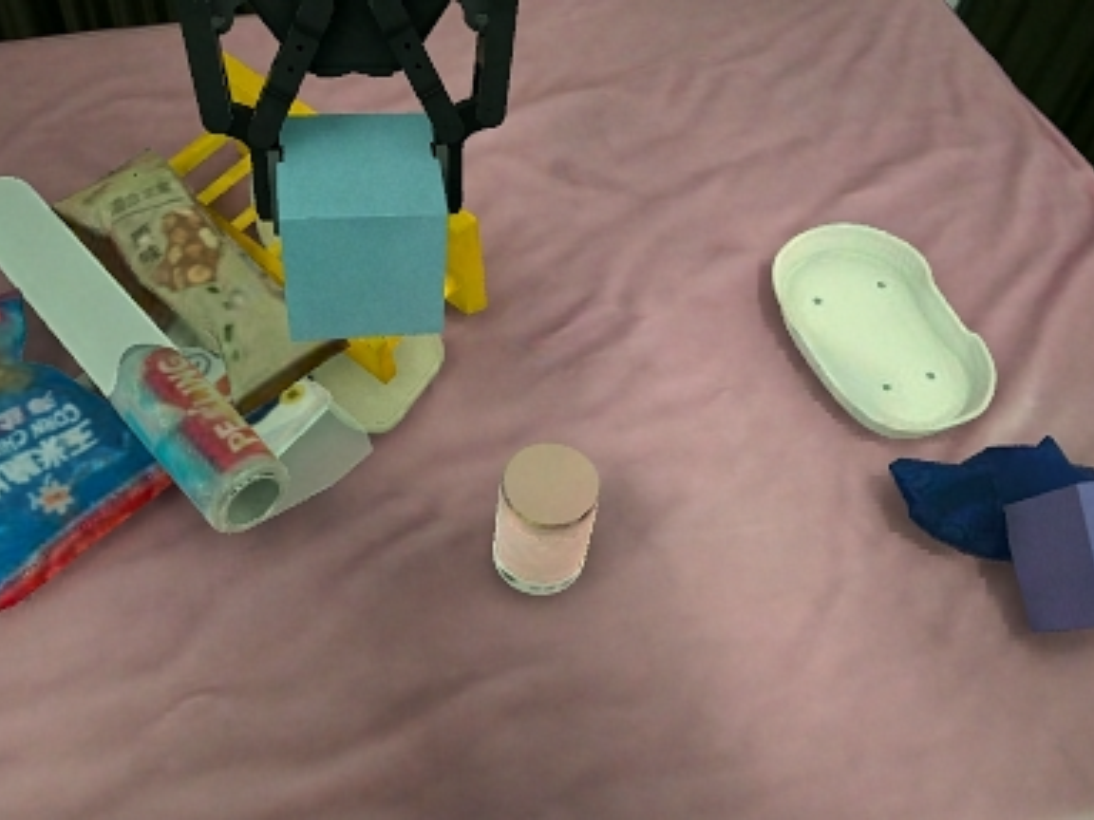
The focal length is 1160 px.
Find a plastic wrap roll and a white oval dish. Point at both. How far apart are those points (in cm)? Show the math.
Plastic wrap roll: pixel (166, 408), depth ≈ 60.1 cm
White oval dish: pixel (893, 365), depth ≈ 73.1 cm
Difference in the image plane ≈ 41.8 cm
Depth difference = 73.1 - 60.1 = 13.0 cm
Total distance = √(difference in the image plane² + depth difference²) = √(41.8² + 13.0²) = 43.8 cm
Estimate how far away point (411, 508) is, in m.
0.649
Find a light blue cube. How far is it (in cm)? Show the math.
Pixel: (366, 237)
Edge pixels: (361, 113), (361, 338)
Size in pixels = 338 - 113 = 225 px
Real size ≈ 9.9 cm
Depth = focal length · real size / size in pixels = 1160 · 9.9 / 225 = 51.0 cm
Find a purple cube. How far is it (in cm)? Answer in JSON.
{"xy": [1055, 536], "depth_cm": 60.1}
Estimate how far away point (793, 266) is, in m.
0.773
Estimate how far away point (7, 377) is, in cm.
63.9
